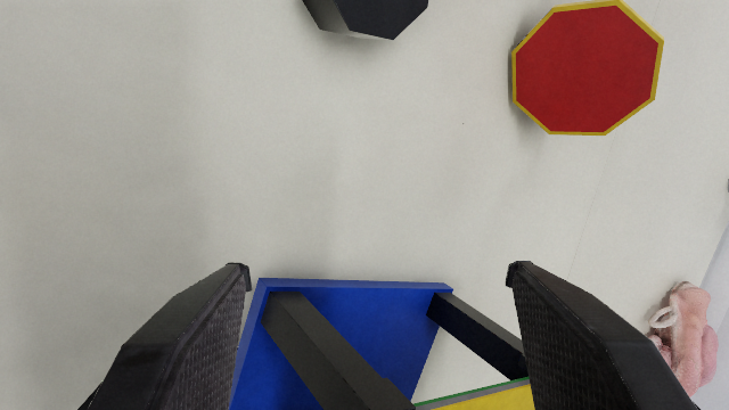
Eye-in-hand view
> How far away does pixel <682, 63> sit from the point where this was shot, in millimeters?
approximately 331 mm
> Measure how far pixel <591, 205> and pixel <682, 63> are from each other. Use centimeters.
approximately 13.4 cm
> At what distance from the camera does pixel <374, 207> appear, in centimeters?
approximately 19.5 cm
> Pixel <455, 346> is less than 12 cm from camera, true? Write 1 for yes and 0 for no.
0
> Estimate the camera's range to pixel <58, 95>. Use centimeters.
approximately 11.5 cm
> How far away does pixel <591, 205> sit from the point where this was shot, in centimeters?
approximately 32.2 cm
